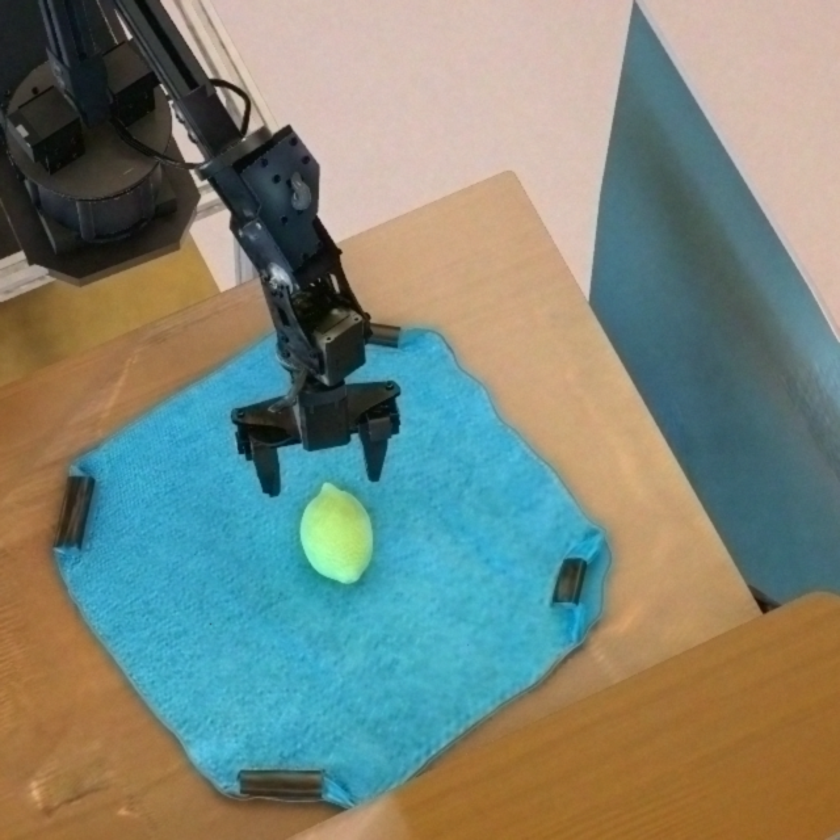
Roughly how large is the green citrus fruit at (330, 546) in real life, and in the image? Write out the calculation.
Actual size ~ 5.1 cm
Edge pixels: (317, 572), (356, 499)
Size in pixels = sqrt((356 - 317)**2 + (572 - 499)**2) = 83 px
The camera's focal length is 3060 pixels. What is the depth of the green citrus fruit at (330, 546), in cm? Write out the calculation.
Depth = focal length * actual size / size in pixels = 3060 * 5.1 / 83 = 188.0 cm
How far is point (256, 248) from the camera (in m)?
1.726
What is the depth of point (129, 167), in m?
1.956
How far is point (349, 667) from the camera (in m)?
1.861
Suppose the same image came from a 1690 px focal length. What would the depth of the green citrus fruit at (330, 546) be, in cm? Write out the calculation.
Depth = focal length * actual size / size in pixels = 1690 * 5.1 / 83 = 103.8 cm
